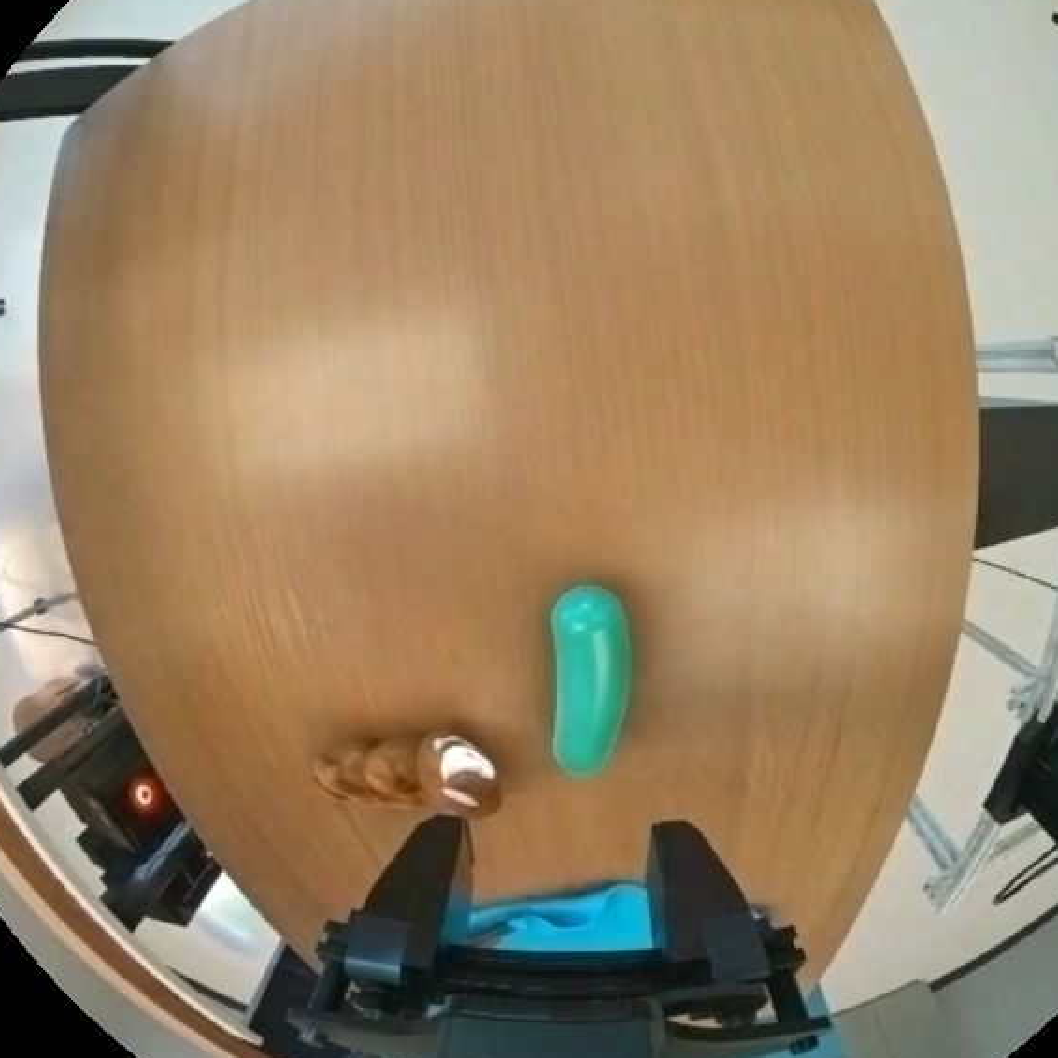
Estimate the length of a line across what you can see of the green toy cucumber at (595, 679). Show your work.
True span ≈ 2.3 cm
Edge pixels: (557, 680), (629, 679)
Span in the image = √((629 - 557)² + (680 - 679)²) = 72 px
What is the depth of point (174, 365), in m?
0.15
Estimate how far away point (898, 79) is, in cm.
11.7
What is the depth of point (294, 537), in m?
0.16
